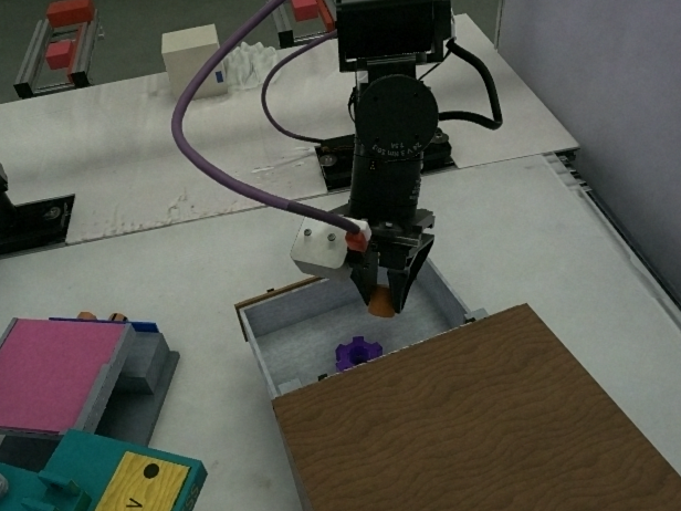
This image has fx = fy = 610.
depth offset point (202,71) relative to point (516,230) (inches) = -15.8
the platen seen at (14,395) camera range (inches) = 22.5
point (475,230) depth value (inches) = 33.6
